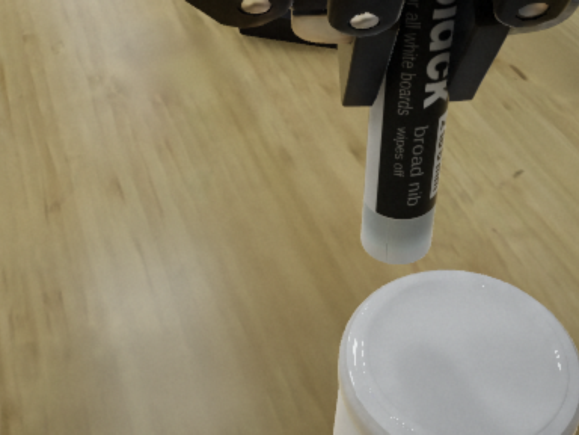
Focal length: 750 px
| camera-to-surface at (394, 227) distance (metres) | 0.18 |
| distance camera to the surface at (536, 431) (metres) | 0.19 |
| the surface at (472, 68) or the surface at (495, 410) farther away | surface at (495, 410) |
| the surface at (394, 227) / the surface at (495, 410) distance (metres) | 0.06 |
| the surface at (560, 431)–the surface at (349, 339) distance (metres) | 0.06 |
| the surface at (401, 289)/the surface at (560, 431) farther from lens | surface at (401, 289) |
